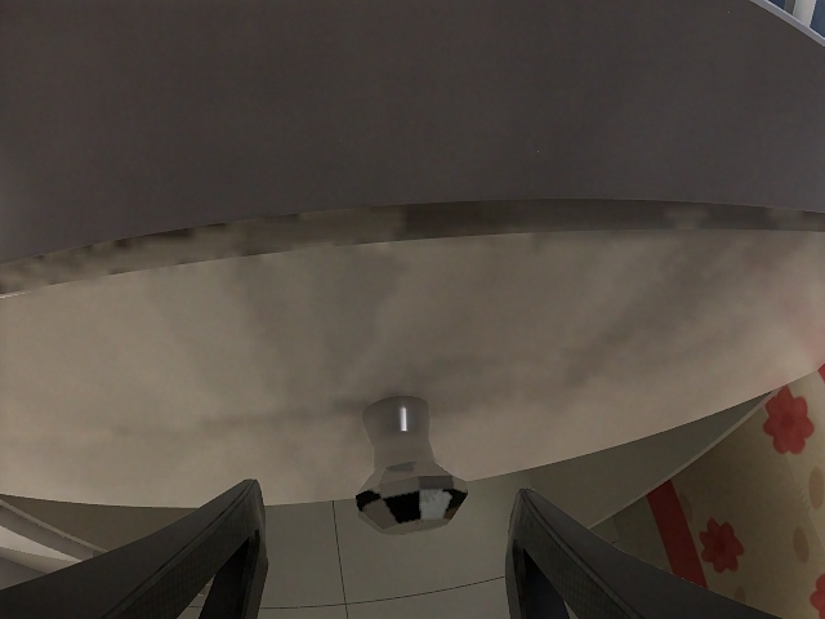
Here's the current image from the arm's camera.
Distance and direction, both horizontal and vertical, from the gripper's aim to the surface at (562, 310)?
right 1.5 in / up 1.8 in

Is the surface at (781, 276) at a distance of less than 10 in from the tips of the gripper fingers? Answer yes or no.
yes

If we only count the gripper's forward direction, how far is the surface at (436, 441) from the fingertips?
1.4 in

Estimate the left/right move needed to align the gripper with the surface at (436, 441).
right 0.6 in

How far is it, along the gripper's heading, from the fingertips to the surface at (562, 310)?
0.3 in

